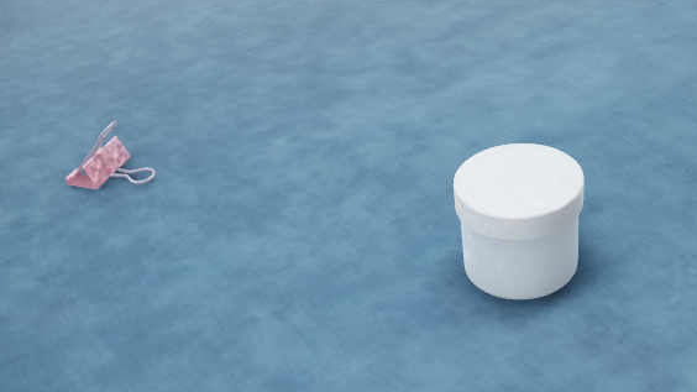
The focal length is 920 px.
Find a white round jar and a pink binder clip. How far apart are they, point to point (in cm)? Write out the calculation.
White round jar: at (502, 271), depth ≈ 37.9 cm
Pink binder clip: at (114, 152), depth ≈ 50.3 cm
Offset across the image ≈ 21.0 cm
Depth offset = 50.3 − 37.9 = 12.4 cm
Distance = √(offset across the image² + depth offset²) = √(21.0² + 12.4²) = 24.4 cm
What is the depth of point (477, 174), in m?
0.381
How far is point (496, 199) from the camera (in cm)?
36.7
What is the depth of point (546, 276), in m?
0.381
